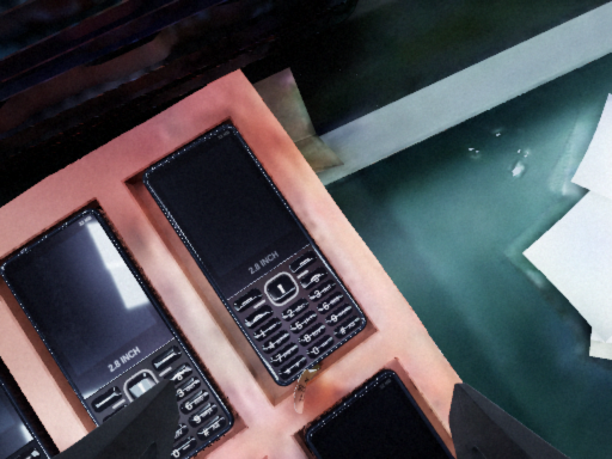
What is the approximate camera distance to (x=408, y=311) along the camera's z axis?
0.195 meters

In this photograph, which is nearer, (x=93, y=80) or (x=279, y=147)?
(x=279, y=147)

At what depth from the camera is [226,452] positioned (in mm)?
183

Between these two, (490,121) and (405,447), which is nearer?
(405,447)

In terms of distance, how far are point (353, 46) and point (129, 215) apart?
9.38 inches

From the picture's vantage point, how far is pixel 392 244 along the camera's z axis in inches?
12.48

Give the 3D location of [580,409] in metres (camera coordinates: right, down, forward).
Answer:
(0.214, 0.140, 0.306)

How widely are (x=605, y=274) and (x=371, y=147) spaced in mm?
204

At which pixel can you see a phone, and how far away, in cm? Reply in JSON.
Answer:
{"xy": [228, 220], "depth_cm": 19.6}

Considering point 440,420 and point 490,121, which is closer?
point 440,420

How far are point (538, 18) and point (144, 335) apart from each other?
15.06 inches

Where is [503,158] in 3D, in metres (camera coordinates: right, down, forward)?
(0.162, -0.058, 0.321)

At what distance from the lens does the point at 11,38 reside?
0.198 m

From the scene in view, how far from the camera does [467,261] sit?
0.315 metres

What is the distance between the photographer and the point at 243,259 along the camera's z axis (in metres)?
0.194

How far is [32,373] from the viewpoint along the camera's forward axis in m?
0.184

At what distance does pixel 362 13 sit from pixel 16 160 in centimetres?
30.2

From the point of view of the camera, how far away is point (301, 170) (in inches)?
7.94
